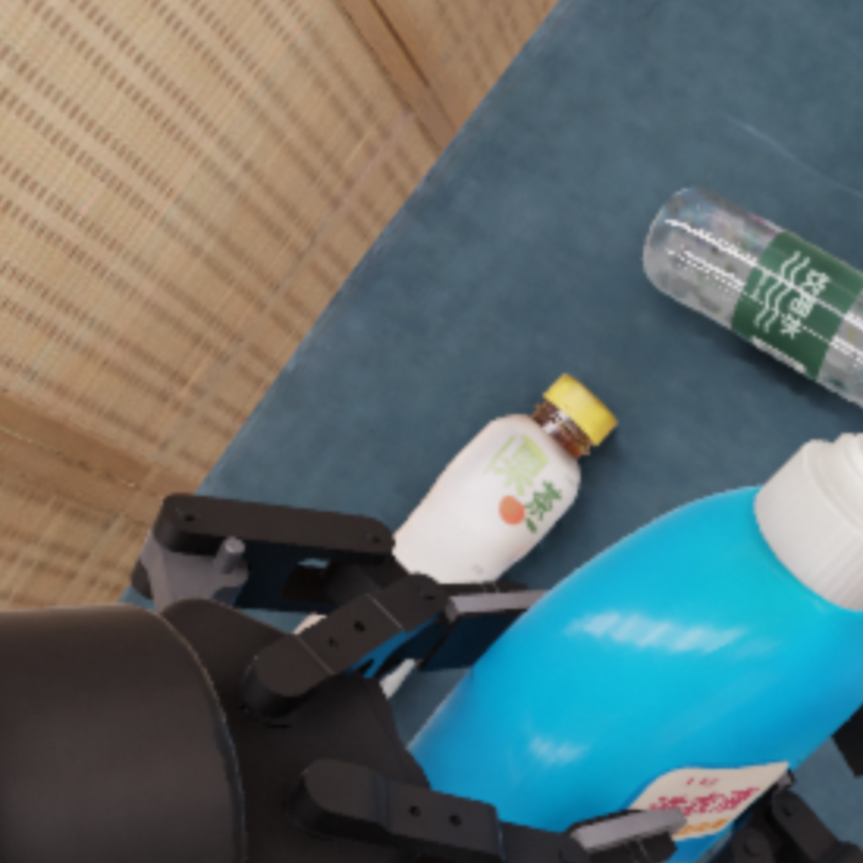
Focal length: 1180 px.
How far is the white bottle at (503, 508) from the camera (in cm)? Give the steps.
Real span ~ 6.3 cm
Edges: (455, 459), (537, 542)
Span in the image = sqrt((537 - 455)**2 + (542 - 459)**2) = 117 px
Distance = focal length * real span / span in the image = 1180 * 6.3 / 117 = 63.5 cm
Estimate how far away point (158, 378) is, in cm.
107.4
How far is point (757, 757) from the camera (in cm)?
25.6
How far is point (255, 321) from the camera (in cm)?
113.4
